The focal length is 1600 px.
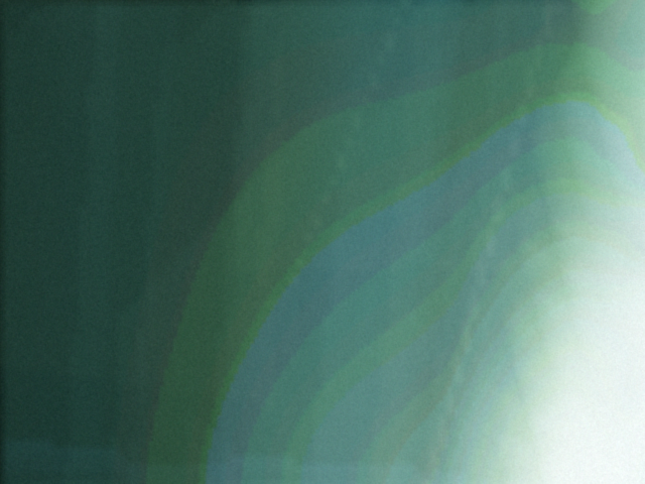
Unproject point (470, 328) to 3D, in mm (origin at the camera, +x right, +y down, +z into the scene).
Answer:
(80, 47, 865)

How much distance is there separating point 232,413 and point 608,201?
0.23 m

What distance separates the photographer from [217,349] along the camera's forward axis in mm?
859

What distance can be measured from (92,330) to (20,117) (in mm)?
119

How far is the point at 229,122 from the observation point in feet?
2.75

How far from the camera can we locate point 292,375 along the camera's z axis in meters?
0.86

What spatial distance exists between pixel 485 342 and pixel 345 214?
104 millimetres

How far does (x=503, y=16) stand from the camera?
0.84 m

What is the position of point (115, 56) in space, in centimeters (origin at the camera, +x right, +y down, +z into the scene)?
(-10.7, -9.6, 82.9)

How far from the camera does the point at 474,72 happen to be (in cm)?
84.2

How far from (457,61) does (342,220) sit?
0.339 ft

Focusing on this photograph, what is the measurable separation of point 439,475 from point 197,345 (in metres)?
0.15

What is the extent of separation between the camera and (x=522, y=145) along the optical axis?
0.85 meters

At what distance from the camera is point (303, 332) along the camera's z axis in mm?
860

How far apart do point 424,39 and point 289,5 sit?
73 mm

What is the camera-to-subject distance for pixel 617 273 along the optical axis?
865 mm

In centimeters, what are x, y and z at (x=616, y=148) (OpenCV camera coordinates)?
(15.7, -5.0, 85.3)

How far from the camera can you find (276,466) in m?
0.87
